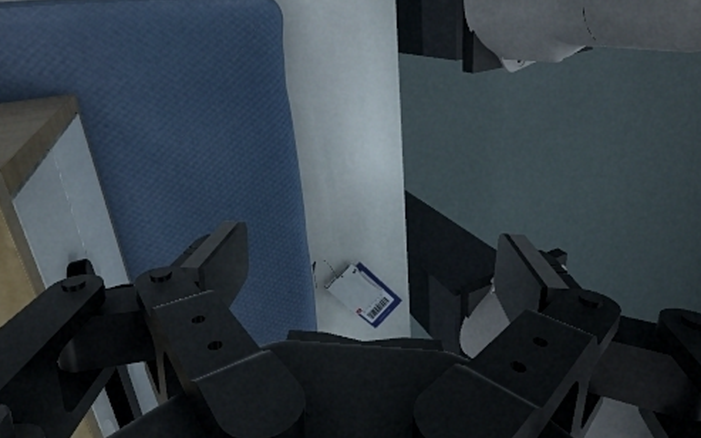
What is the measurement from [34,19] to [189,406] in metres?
0.356

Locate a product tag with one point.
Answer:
(376, 307)

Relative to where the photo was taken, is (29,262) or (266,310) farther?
(266,310)

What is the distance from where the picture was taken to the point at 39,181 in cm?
20.7

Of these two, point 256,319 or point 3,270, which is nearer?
point 3,270

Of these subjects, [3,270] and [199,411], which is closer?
[199,411]

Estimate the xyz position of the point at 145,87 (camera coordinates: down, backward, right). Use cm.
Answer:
(-11.2, -34.4, -17.4)

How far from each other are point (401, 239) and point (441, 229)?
294mm

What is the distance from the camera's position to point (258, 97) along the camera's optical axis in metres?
0.386

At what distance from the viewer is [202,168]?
393 millimetres

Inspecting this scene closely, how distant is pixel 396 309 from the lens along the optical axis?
25.06 inches

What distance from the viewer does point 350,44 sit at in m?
0.443

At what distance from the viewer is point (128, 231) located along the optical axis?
390 millimetres

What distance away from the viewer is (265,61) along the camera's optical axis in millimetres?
375

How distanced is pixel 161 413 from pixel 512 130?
5.511ft

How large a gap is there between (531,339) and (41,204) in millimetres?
225

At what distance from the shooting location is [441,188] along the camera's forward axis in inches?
60.97

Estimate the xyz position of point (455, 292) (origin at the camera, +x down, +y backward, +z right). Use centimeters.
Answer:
(11.1, -69.2, 16.5)
